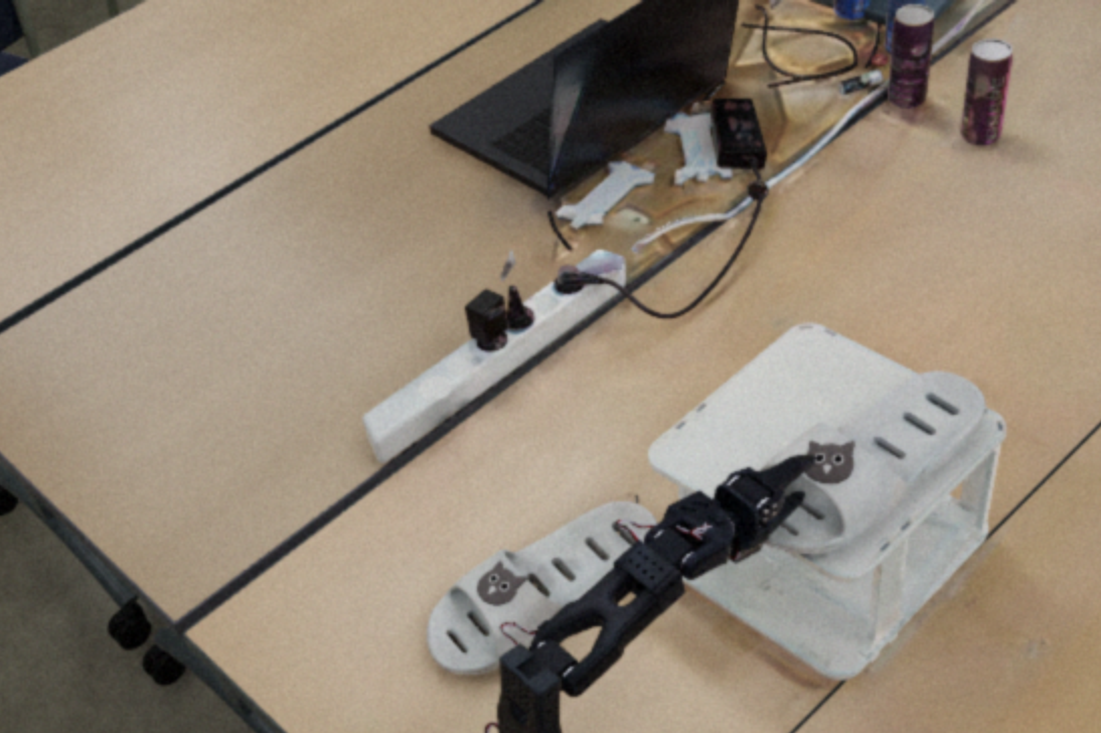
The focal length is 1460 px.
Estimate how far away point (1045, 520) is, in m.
1.488
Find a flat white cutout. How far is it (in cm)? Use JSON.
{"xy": [687, 131], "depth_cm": 200.5}
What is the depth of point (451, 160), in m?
2.032
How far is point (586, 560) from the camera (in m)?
1.500
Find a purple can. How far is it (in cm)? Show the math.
Pixel: (989, 57)
Edges: (980, 146), (993, 38)
Apparent size = √((993 - 980)² + (146 - 38)²) = 109 px
Real size ≈ 13.9 cm
Depth = focal length · real size / apparent size = 1460 · 13.9 / 109 = 186.2 cm
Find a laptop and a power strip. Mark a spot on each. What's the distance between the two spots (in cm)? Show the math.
Laptop: at (637, 53), depth ≈ 186.8 cm
Power strip: at (526, 327), depth ≈ 170.9 cm
Difference in the image plane ≈ 39.0 cm
Depth difference = 186.8 - 170.9 = 15.9 cm
Straight-line distance = √(difference in the image plane² + depth difference²) = √(39.0² + 15.9²) = 42.1 cm
